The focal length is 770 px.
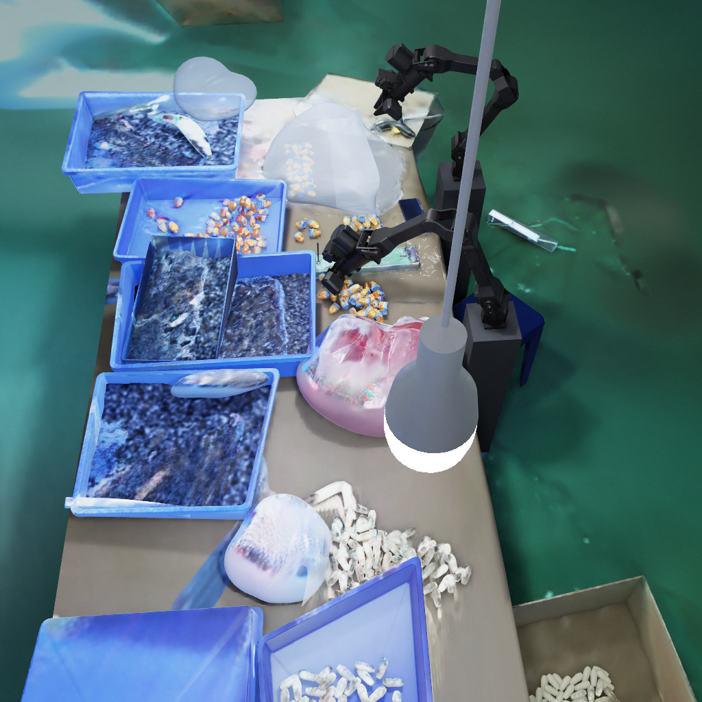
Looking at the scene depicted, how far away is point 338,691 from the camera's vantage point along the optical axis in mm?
1584

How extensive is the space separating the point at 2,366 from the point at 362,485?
179.2 cm

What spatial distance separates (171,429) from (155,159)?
3.478 feet

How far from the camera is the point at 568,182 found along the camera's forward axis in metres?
3.597

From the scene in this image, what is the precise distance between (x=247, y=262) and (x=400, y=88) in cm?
69.6

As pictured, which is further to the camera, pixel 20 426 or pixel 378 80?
pixel 20 426

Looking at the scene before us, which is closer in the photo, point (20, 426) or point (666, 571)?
point (666, 571)

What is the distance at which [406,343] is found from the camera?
2.013 metres

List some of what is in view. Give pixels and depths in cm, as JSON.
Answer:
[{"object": "pale plastic bag", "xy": [275, 546], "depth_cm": 172.0}, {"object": "blue bin", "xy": [94, 179], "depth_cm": 249.0}, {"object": "open box", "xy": [659, 645], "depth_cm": 202.9}, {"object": "large translucent plastic bag", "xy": [312, 143], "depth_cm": 247.9}]

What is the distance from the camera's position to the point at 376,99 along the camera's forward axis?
2.822 metres

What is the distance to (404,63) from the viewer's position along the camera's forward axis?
2232 millimetres

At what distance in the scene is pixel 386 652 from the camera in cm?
167.4

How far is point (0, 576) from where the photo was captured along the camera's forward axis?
2.510 meters

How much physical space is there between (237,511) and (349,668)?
421mm

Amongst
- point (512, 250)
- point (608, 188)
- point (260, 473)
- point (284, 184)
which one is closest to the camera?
point (260, 473)

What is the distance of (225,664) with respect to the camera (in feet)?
5.183

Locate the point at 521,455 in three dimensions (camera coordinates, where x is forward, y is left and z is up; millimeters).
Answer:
(2753, -610, -374)

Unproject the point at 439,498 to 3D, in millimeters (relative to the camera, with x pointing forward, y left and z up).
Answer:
(1887, -218, -361)
